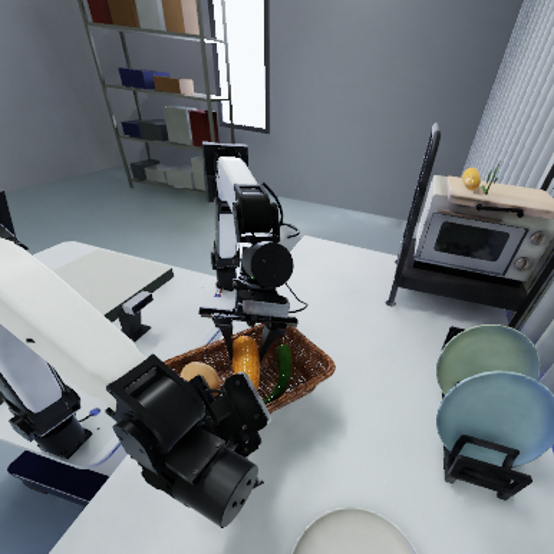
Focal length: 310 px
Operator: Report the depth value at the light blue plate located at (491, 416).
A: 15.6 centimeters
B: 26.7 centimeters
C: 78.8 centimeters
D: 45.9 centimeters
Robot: D
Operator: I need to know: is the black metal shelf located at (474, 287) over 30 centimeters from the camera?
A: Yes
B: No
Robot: A
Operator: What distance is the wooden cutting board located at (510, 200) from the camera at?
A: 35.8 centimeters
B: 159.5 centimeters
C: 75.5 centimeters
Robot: C
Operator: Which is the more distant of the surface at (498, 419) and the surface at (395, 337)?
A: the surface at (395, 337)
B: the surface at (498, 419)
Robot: A
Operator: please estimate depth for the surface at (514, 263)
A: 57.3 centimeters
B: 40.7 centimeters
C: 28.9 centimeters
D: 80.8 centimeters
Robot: D
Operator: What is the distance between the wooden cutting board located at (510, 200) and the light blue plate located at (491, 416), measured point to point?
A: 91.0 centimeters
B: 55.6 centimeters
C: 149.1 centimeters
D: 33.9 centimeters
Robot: B
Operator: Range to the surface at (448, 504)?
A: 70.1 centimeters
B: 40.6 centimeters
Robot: B
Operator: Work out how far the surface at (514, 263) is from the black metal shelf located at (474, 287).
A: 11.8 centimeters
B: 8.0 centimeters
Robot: A
